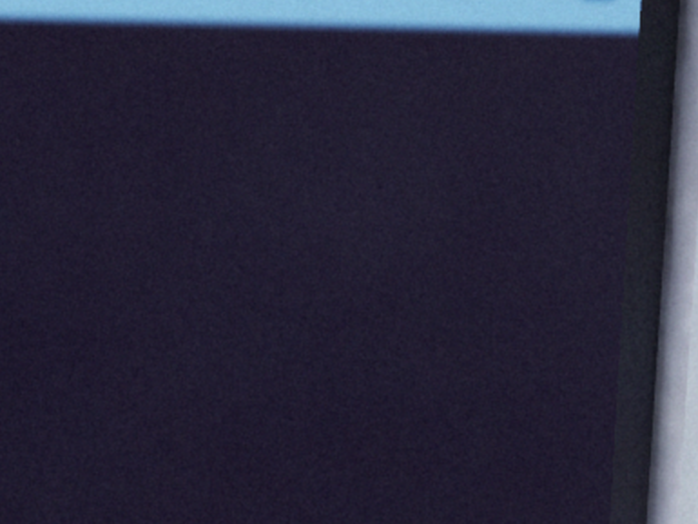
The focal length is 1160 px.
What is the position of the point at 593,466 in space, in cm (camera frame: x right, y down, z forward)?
(2.0, 1.7, 9.7)

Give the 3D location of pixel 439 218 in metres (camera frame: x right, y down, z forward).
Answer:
(0.007, -0.003, 0.092)

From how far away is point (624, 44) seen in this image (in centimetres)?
9.3

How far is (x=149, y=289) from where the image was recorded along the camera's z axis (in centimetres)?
9.0

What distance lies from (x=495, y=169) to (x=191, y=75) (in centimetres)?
2.5

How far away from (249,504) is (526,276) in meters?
0.03

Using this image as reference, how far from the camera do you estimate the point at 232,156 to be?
0.294 ft

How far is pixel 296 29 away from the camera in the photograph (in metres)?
0.09

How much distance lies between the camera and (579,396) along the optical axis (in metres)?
0.10

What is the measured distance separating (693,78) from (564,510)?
0.118 ft

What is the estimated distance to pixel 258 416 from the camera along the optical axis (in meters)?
0.09

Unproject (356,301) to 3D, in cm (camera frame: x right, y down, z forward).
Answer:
(0.1, 0.3, 9.2)

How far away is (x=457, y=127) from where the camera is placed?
92mm

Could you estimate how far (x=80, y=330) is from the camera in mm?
90

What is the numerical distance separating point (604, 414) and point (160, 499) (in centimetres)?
3.7

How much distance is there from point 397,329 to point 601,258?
0.02m

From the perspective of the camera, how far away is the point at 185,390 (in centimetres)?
9.1
